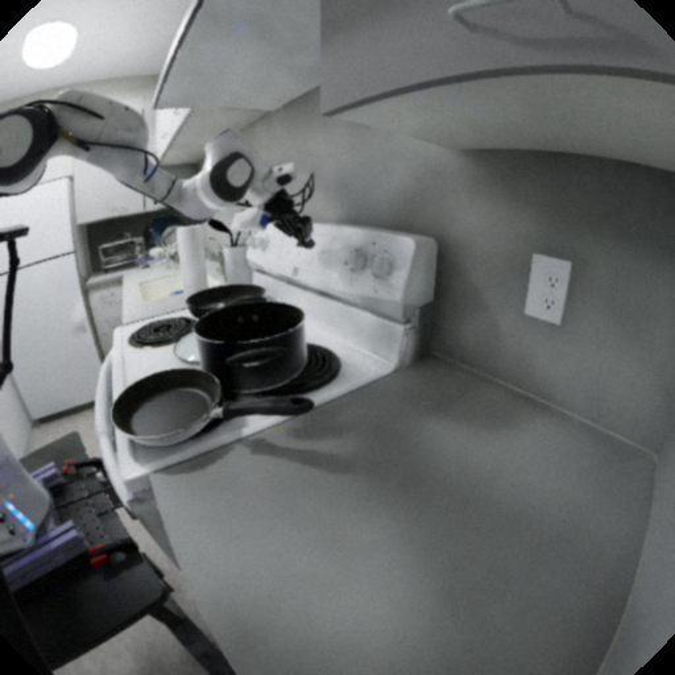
[request] Measure how far the point at (x=514, y=352) and the paper towel roll at (x=189, y=257) are from each other.
A) 44 inches
B) 95 inches
[reply] A
[request] What's the camera's distance to the silver toaster oven at (x=139, y=247)?
A) 79 inches
B) 131 inches
[reply] A
[request] I'd like the distance from the camera to the stove knob at (x=377, y=268).
A) 24 inches
B) 42 inches
C) 133 inches
D) 75 inches
[reply] A
[request] Compute the depth of the small black frying pan at (x=150, y=409) in camera coordinates.
A) 6 inches
B) 11 inches
C) 19 inches
[reply] C
